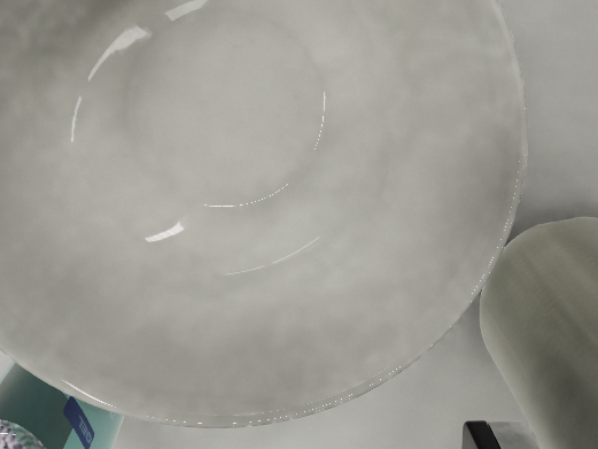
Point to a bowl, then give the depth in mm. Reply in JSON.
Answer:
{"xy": [299, 167], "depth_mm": 251}

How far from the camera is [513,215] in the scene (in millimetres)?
181

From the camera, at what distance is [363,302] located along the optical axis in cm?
22.2

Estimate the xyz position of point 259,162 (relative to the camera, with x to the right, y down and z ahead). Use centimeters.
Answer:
(-1.4, -2.2, 25.0)

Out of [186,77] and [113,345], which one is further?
[186,77]

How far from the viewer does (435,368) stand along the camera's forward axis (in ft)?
0.940

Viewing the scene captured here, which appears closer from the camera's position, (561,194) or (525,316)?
(525,316)

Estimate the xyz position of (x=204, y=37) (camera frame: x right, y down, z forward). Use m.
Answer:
(-0.031, -0.062, 0.237)

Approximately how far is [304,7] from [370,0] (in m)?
0.024

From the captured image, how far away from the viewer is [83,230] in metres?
0.235

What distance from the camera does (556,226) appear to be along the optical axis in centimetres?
24.9

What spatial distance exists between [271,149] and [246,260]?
39 millimetres

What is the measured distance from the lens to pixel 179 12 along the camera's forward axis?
0.232 meters

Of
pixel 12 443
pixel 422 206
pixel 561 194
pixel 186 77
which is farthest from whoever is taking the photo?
pixel 561 194

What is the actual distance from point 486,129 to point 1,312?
0.136 metres

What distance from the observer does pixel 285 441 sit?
0.296 meters

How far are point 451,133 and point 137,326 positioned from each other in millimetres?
111

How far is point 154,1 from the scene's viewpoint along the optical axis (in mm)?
227
